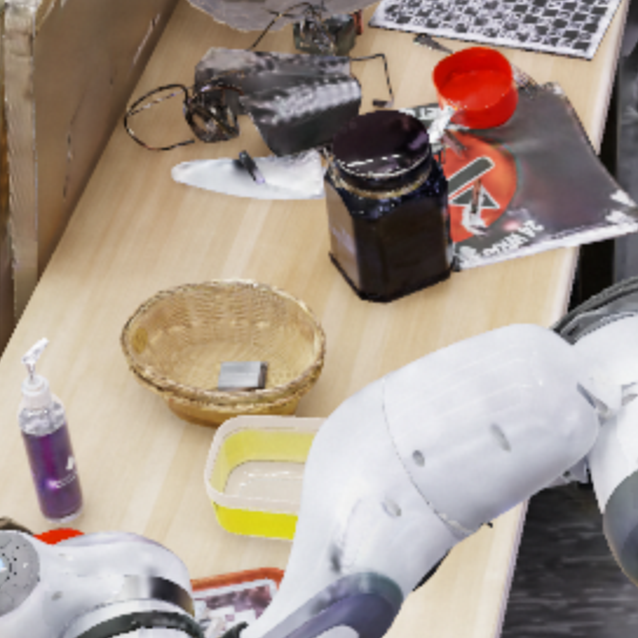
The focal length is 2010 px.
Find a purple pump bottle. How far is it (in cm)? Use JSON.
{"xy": [48, 472], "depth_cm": 197.8}
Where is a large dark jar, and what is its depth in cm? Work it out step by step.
Position in the image: (392, 214)
Opposite edges: (377, 110), (397, 300)
Size in the image = sqrt((397 - 377)^2 + (300 - 110)^2) = 191 px
Real size: about 21.2 cm
Distance from the camera = focal length * real size / size in the image = 2010 * 21.2 / 191 = 223.1 cm
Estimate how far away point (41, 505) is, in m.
2.02
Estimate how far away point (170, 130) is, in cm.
252.2
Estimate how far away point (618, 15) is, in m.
2.61
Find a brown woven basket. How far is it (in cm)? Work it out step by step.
Position in the image: (188, 367)
Opposite edges: (119, 342), (325, 342)
Size in the image = 325 - 119 = 206 px
Real size: about 22.1 cm
Distance from the camera = focal length * real size / size in the image = 2010 * 22.1 / 206 = 215.6 cm
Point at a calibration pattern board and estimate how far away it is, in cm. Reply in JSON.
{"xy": [547, 8], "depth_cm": 262.5}
